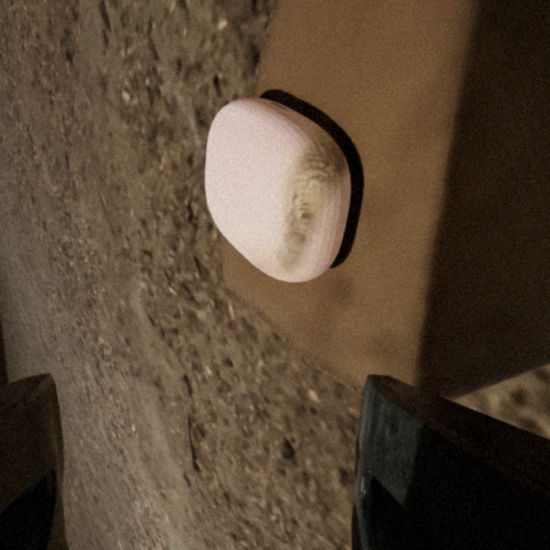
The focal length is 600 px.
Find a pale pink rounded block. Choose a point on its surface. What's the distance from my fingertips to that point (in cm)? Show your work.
Where the fingertips would meet: at (204, 424), depth ≈ 7.4 cm
Pale pink rounded block: at (302, 200), depth ≈ 16.0 cm
Ahead = object depth - fingertip depth = 16.0 - 7.4 = 8.6 cm
Right of the fingertips ≈ 2.6 cm
Down from the fingertips ≈ -4.4 cm
Total distance = √(ahead² + right² + down²) = √(8.6² + 2.6² + (-4.4)²) = 10.0 cm
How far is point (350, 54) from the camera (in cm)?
15.8
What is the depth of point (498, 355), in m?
0.185
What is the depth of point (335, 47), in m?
0.163
